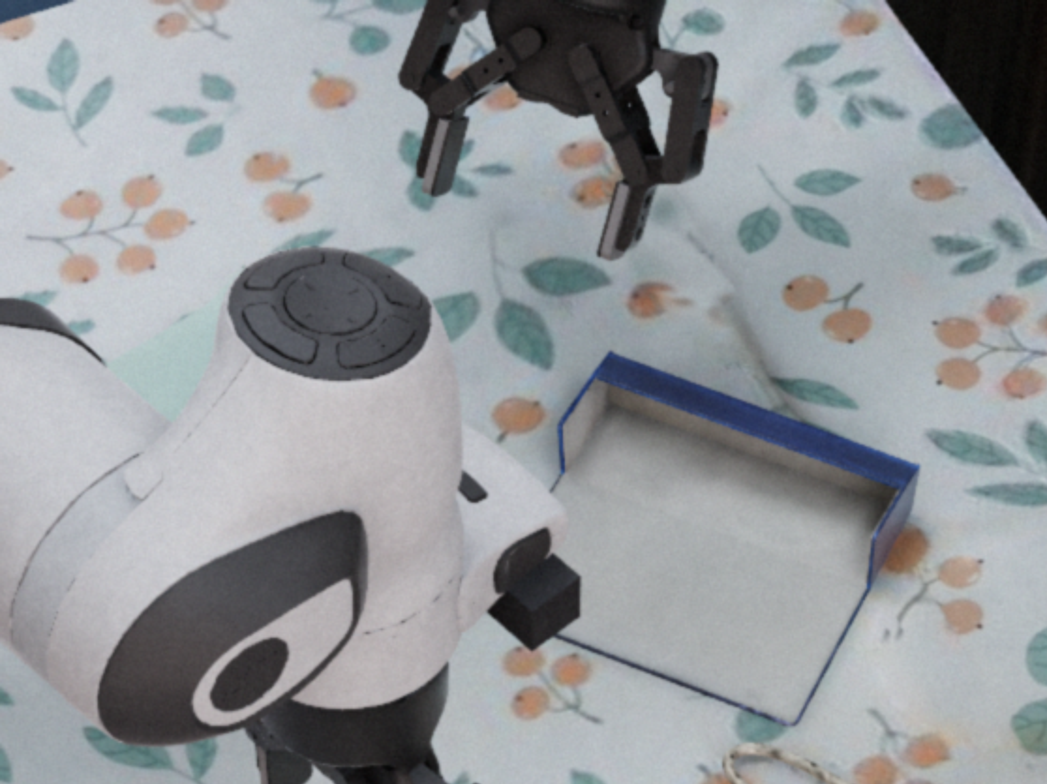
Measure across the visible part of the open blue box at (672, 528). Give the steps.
Real span ≈ 15.9 cm
Edge pixels: (553, 485), (864, 599)
Span in the image = √((864 − 553)² + (599 − 485)²) = 331 px
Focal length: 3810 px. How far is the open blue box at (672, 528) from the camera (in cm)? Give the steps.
Distance = focal length × real span / span in the image = 3810 × 15.9 / 331 = 183.0 cm
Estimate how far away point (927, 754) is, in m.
1.710
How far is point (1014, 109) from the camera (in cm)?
224.8
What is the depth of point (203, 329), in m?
1.868
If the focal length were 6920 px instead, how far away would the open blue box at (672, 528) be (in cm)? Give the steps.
Distance = focal length × real span / span in the image = 6920 × 15.9 / 331 = 332.4 cm
